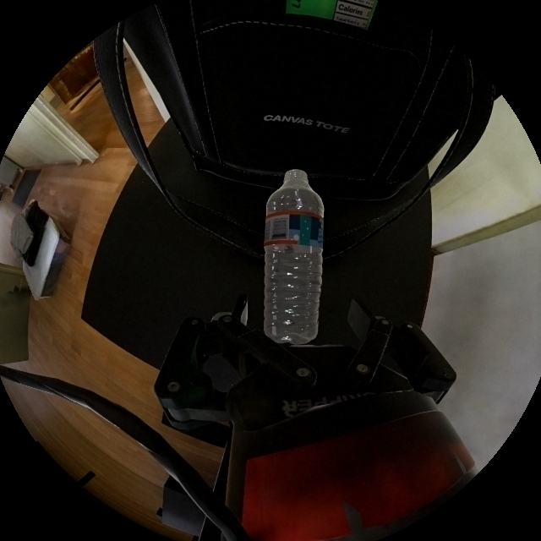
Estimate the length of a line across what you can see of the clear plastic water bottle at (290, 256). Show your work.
True size ≈ 5.9 cm
Edge pixels: (264, 256), (322, 257)
Size in pixels = √((322 − 264)² + (257 − 256)²) = 58 px
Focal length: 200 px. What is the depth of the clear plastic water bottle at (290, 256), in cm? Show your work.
Distance = focal length × true size / size in pixels = 200 × 5.9 / 58 = 20.3 cm
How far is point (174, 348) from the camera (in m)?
0.081
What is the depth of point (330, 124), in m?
0.138
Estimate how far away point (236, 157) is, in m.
0.213
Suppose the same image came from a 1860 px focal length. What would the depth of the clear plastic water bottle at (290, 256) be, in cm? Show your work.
Distance = focal length × true size / size in pixels = 1860 × 5.9 / 58 = 189.2 cm
